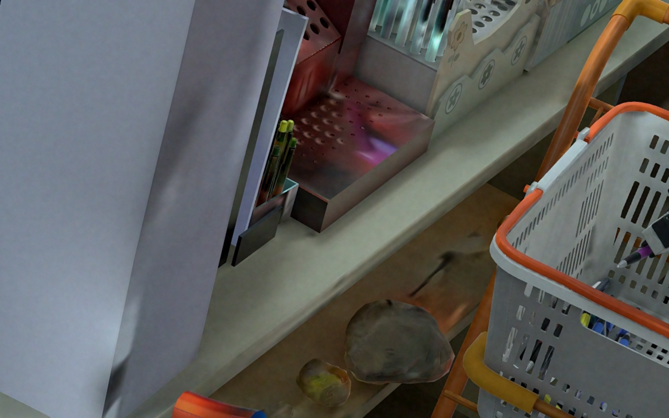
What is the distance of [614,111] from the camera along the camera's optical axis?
2.541m

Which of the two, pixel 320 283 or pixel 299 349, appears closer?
pixel 320 283

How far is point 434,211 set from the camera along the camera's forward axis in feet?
7.715

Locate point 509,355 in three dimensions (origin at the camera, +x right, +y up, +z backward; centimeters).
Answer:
(18.0, -15.0, -224.5)

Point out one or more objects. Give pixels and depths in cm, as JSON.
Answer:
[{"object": "orange cart", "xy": [474, 371], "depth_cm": 225.6}, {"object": "white basket", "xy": [583, 215], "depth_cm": 253.7}]

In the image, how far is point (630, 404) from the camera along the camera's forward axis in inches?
86.80

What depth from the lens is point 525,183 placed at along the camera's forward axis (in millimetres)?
2986

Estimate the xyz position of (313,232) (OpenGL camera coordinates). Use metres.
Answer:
(-0.021, -0.024, -2.252)

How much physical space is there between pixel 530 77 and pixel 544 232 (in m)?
0.311

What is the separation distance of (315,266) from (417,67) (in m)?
0.314

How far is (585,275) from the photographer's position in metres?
2.625

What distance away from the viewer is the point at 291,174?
7.398ft

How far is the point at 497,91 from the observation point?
8.458 ft

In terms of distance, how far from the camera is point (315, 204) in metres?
2.241

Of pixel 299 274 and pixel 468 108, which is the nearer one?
pixel 299 274

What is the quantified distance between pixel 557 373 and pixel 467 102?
1.323ft

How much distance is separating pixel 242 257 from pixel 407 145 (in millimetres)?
282

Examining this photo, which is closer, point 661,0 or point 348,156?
point 348,156
